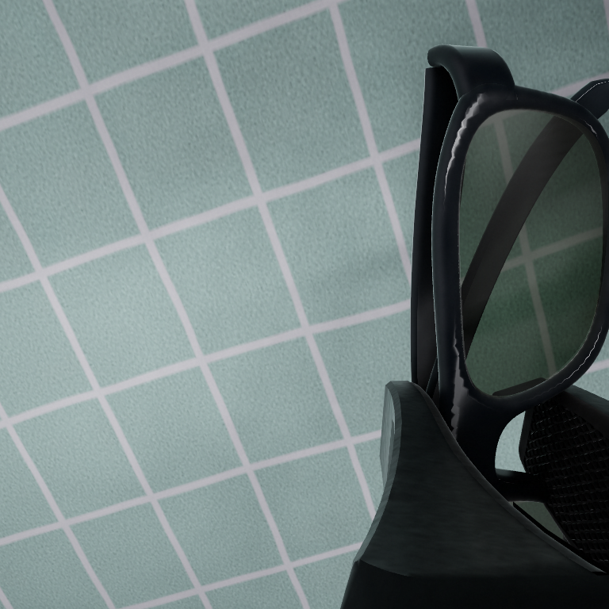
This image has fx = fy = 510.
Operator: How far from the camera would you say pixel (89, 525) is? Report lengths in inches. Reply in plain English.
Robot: The camera is 8.0 inches from pixel (89, 525).
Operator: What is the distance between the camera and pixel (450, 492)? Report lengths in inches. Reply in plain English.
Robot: Somewhere near 2.5 inches.
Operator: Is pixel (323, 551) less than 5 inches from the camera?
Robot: no
